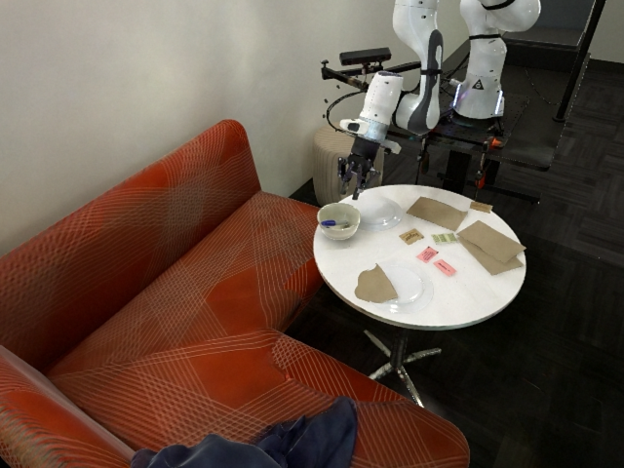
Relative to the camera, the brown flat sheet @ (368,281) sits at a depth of 1.14 m.
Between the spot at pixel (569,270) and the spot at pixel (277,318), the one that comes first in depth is the spot at pixel (277,318).
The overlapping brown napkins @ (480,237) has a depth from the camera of 1.26 m.
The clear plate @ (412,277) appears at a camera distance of 1.14 m.
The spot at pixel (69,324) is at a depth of 1.31 m.
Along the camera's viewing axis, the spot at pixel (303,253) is 1.63 m out.
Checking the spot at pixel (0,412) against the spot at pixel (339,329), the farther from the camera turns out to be the spot at pixel (339,329).
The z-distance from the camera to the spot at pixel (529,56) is 1.92 m.
